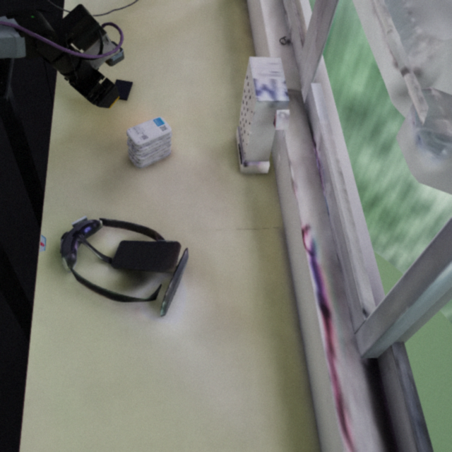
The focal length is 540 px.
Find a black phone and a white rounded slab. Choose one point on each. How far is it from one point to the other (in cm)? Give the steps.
Black phone: pixel (137, 258), depth: about 120.5 cm
White rounded slab: pixel (137, 135), depth: about 132.0 cm
Offset in the image plane: about 29.1 cm
Depth offset = 132.0 - 120.5 = 11.5 cm
Distance = sqrt(offset in the image plane^2 + depth offset^2) = sqrt(29.1^2 + 11.5^2) = 31.3 cm
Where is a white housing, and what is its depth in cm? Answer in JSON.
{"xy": [265, 165], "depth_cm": 139.1}
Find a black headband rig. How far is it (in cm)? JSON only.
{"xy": [68, 241], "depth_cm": 119.2}
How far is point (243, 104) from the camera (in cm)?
138.2
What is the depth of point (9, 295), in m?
1.588
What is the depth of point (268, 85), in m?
1.238
